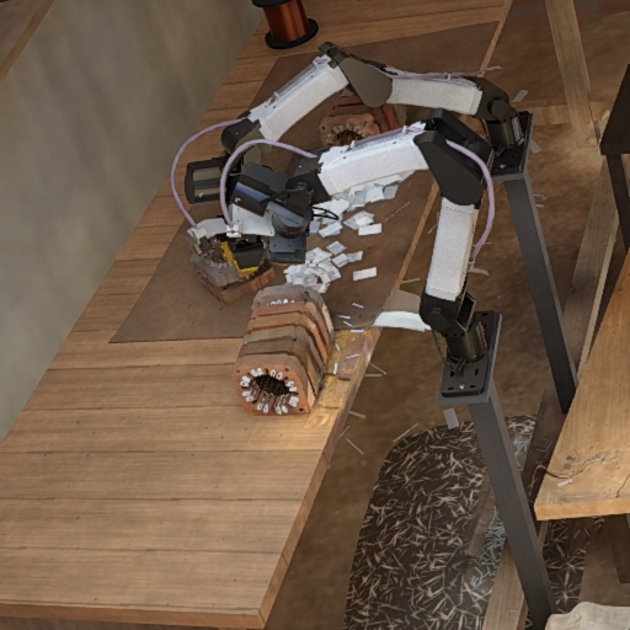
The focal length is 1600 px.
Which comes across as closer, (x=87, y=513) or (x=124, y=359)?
(x=87, y=513)

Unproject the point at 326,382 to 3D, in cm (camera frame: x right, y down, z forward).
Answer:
(2.0, 11.3, 268.7)

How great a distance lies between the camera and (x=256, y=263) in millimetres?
2895

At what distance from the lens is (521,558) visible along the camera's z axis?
2.854 metres

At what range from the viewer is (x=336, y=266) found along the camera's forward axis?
2.943 metres

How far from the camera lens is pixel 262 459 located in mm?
2576

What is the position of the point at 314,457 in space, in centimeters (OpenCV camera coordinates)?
(-0.1, 22.6, 254.5)

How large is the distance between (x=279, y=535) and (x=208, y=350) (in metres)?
0.527

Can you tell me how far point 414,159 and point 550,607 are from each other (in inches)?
39.41

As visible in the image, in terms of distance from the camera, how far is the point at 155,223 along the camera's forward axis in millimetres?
3259

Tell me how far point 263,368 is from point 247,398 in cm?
7.6

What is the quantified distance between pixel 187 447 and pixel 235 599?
0.380 meters

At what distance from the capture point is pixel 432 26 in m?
3.593

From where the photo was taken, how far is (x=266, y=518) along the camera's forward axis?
246.4 cm

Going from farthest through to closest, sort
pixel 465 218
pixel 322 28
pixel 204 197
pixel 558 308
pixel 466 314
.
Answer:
pixel 322 28 → pixel 558 308 → pixel 204 197 → pixel 466 314 → pixel 465 218

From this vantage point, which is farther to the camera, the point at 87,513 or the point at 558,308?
the point at 558,308

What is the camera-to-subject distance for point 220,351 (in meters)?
2.841
